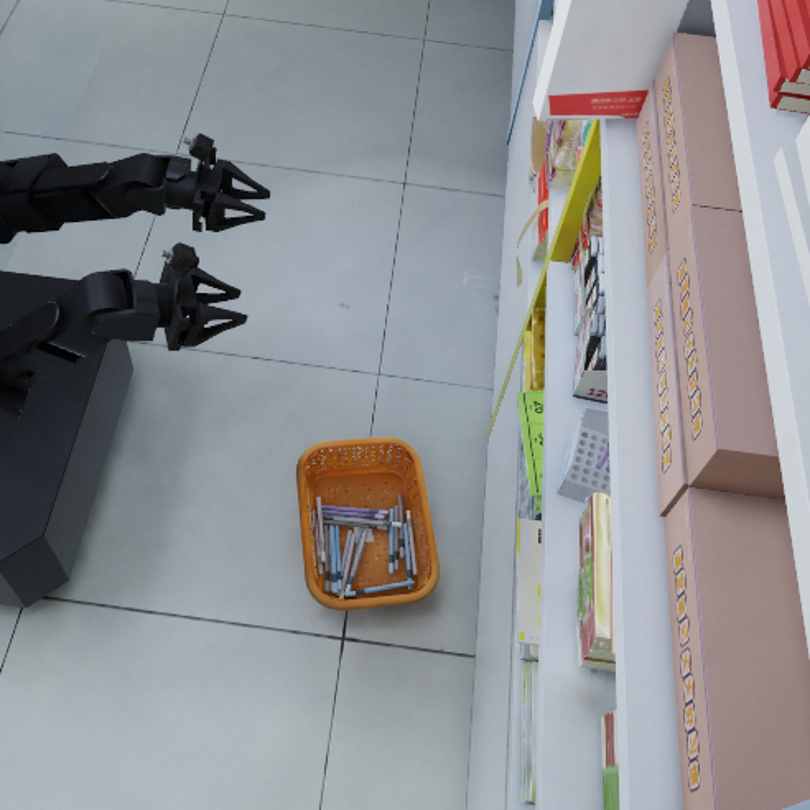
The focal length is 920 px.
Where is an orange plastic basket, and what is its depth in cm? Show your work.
Position in the image: (315, 585)
Endpoints: (301, 529), (431, 517)
Size in pixels = sqrt((431 - 301)^2 + (529 - 517)^2) = 131 px
Real size ≈ 25.0 cm
Distance from the camera = focal length * real size / size in pixels = 920 * 25.0 / 131 = 175.6 cm
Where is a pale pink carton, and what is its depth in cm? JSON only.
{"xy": [651, 150], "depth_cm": 109.3}
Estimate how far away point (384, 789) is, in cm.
157.9
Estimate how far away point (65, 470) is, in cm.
161.7
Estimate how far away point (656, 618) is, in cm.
82.0
